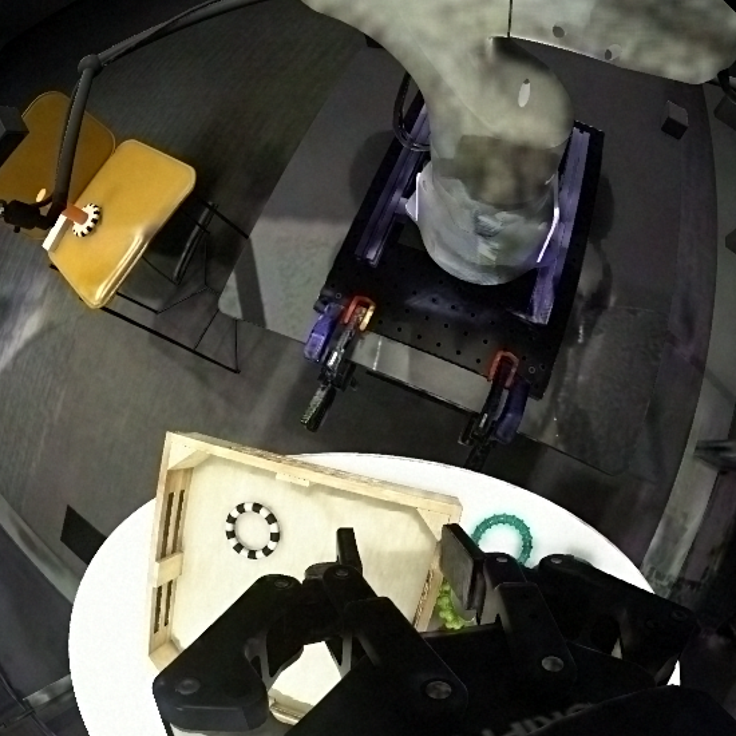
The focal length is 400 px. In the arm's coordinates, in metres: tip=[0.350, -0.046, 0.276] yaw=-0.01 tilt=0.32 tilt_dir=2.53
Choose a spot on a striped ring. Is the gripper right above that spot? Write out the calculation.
Striped ring: pixel (258, 507)
Where the gripper would land: (411, 484)
Offset right in the image ~ -0.149 m
Offset up in the image ~ -0.024 m
Image right, in the arm's axes = (cos(yaw), sin(yaw)) = (cos(-0.01), sin(-0.01)) = (1.000, -0.010)
Image up, in the arm's axes = (-sin(yaw), cos(yaw)) = (0.010, 1.000)
Move = offset right * image right + offset up * image up = -0.149 * (1.000, -0.010) + (-0.024) * (0.010, 1.000) = (-0.149, -0.023) m
Goal = tip + move = (0.350, -0.046) + (-0.149, -0.023) = (0.201, -0.069) m
Distance to move = sqrt((-0.149)**2 + (-0.023)**2) = 0.151 m
Lined up (within 0.02 m)? 0.151 >= 0.02, so no
